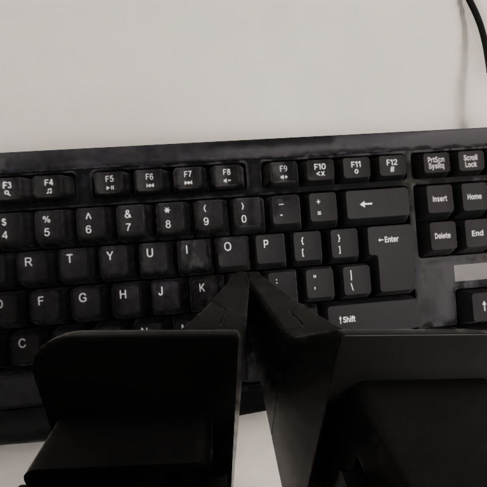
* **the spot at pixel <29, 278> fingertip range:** 10 cm
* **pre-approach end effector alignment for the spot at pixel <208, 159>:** 2 cm to the left and 5 cm up
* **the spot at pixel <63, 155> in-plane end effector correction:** 9 cm to the left and 5 cm up
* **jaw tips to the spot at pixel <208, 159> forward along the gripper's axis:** 4 cm
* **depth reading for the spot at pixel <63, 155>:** 12 cm
